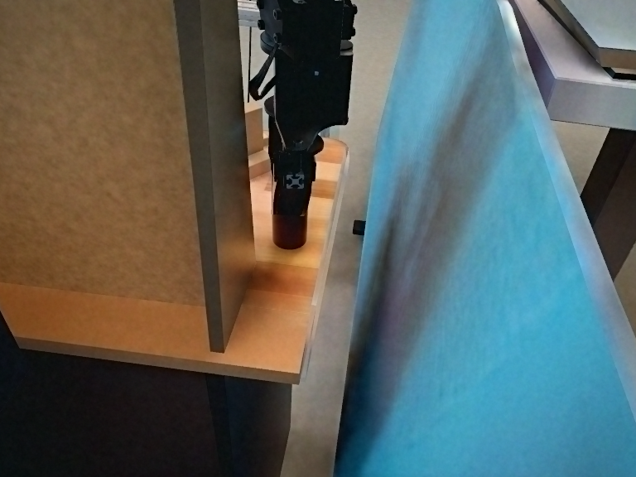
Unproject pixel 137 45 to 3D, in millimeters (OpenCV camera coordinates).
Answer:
(-82, -89, 245)

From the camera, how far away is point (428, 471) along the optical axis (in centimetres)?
23.0

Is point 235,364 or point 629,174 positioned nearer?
point 235,364

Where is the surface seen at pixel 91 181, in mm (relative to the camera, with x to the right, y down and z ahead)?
(-125, -32, 299)

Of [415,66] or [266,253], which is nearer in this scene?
[266,253]

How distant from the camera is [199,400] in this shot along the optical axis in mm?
362

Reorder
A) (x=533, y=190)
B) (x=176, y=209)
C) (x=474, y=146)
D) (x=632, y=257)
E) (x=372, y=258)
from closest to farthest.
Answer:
(x=533, y=190), (x=474, y=146), (x=176, y=209), (x=372, y=258), (x=632, y=257)

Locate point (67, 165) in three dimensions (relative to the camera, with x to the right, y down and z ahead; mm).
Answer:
(-136, -40, 294)

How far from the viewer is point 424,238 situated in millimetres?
354

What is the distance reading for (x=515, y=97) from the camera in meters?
0.23

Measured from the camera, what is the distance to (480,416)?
0.605 feet

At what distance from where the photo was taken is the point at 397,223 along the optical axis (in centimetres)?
49.6

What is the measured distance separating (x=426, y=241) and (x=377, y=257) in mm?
262

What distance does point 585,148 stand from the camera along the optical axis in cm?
167.5

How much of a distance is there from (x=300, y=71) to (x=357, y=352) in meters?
0.37

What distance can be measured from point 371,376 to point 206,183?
26.1 centimetres

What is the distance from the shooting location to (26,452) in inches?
17.61

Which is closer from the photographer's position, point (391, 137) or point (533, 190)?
point (533, 190)

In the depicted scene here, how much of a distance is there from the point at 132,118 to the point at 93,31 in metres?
0.04

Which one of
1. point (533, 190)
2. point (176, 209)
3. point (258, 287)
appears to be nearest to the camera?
point (533, 190)

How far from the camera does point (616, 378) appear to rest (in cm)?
11.2

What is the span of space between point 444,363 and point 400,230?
0.24 metres

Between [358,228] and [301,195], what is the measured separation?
920 millimetres
